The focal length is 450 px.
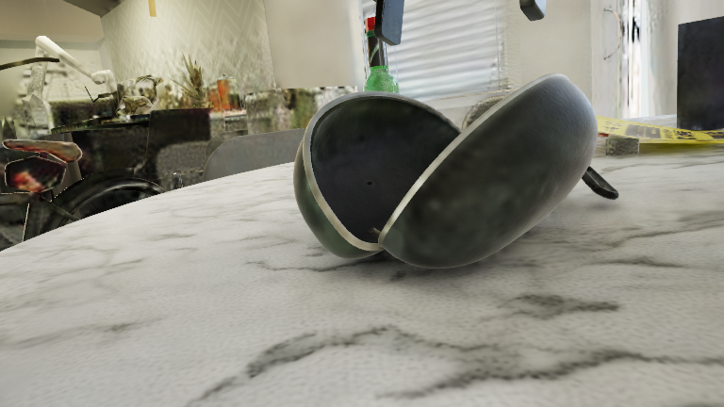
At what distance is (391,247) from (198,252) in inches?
4.75

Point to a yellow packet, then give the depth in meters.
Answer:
(632, 132), 0.408 meters

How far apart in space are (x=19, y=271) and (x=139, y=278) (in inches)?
3.32

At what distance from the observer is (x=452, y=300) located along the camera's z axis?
13.9cm

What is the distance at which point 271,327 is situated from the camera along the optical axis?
13.4cm

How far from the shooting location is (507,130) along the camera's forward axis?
14.0cm

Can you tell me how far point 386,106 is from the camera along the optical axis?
250 mm

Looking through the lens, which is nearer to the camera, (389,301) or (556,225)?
(389,301)

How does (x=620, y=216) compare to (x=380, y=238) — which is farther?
(x=620, y=216)

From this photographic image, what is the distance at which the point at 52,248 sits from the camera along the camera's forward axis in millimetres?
274

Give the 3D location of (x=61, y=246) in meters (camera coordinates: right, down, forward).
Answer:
(-0.186, 0.027, 0.277)

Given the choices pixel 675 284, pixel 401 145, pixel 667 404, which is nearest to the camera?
pixel 667 404

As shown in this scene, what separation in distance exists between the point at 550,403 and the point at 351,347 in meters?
0.05

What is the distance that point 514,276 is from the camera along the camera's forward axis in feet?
0.50

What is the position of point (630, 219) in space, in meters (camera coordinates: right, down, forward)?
(0.120, 0.007, 0.200)

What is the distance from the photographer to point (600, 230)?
19.0cm

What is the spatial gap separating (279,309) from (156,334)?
3.8cm

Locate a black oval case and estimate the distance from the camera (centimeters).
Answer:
(437, 173), 13.6 centimeters

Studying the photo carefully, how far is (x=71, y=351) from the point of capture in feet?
0.43
